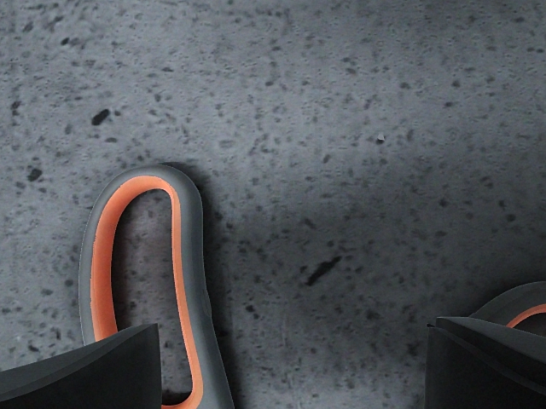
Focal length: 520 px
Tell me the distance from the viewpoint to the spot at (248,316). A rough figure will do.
It's roughly 14 centimeters from the lens.
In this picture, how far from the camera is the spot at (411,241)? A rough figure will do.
Depth: 15 centimeters.
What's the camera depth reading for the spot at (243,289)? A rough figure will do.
Estimated at 15 centimeters.
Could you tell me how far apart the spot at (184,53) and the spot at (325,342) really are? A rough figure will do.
Best guess: 10 centimeters.
